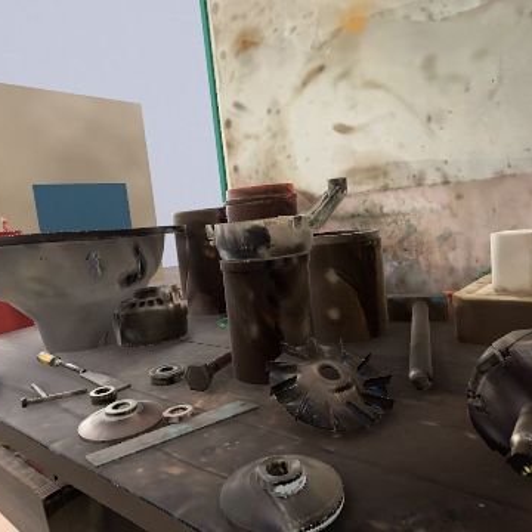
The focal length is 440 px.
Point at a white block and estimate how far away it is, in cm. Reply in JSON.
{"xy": [509, 256], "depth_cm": 48.7}
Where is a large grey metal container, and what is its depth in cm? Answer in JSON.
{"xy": [42, 280], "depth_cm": 59.2}
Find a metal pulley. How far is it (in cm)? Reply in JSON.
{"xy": [127, 415], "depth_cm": 39.5}
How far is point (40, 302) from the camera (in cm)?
63.0
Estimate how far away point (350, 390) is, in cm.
37.0
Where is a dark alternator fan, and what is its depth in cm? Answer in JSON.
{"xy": [334, 407], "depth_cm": 35.9}
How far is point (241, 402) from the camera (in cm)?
41.8
